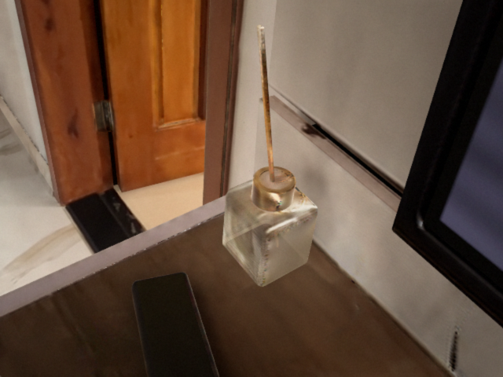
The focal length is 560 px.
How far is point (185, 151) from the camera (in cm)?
163.0
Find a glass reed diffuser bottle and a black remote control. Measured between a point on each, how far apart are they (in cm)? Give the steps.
Glass reed diffuser bottle: pixel (277, 225), depth ≈ 40.0 cm
Black remote control: pixel (169, 347), depth ≈ 37.3 cm
Gap across the image ≈ 10.9 cm
Depth gap = 40.0 − 37.3 = 2.7 cm
Distance = √(gap across the image² + depth gap²) = √(10.9² + 2.7²) = 11.2 cm
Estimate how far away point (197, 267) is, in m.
0.448
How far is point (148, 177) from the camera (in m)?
1.637
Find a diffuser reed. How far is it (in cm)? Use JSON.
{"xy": [262, 52], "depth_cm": 32.8}
